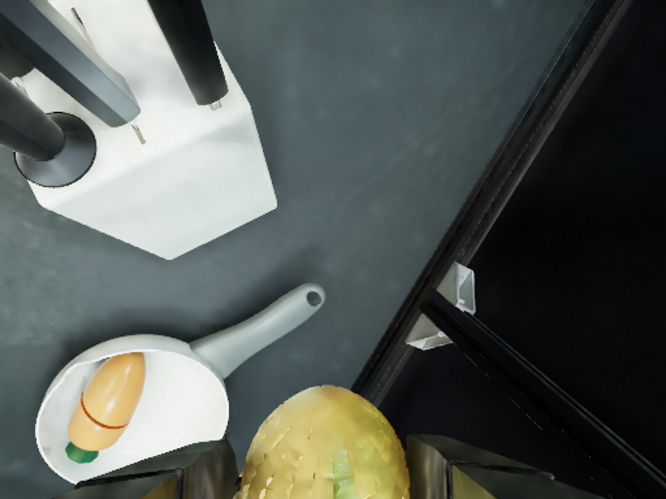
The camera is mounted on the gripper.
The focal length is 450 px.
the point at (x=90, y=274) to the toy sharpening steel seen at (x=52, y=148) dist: 17.6cm
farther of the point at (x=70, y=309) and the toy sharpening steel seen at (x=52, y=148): the point at (x=70, y=309)
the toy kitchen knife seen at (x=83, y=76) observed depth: 11.4cm
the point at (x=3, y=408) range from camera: 29.3cm
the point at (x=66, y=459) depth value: 29.7cm
